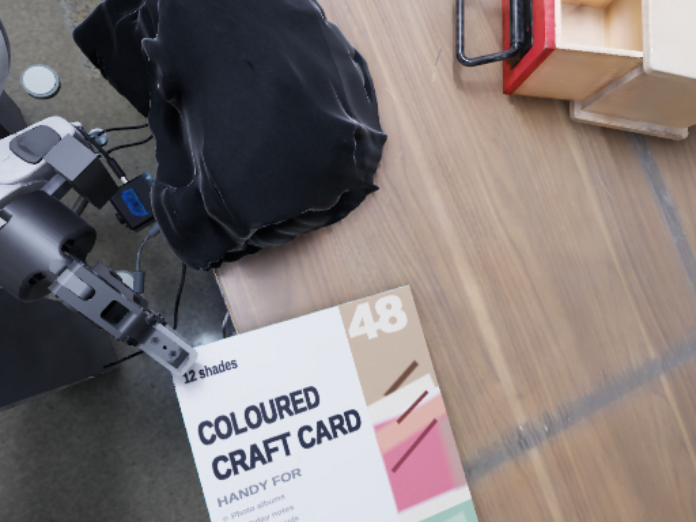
estimated depth of the red fronted wooden drawer seen at (558, 21) (cm) = 46.2
the wooden box seen at (692, 4) depth (from camera) (cm) = 47.5
more distant: the point at (176, 515) or the point at (555, 303) = point at (176, 515)
dist the wooden box seen at (692, 4) to the point at (99, 233) (cm) = 119.3
the point at (99, 233)/the point at (60, 214) farther from lens = point at (99, 233)
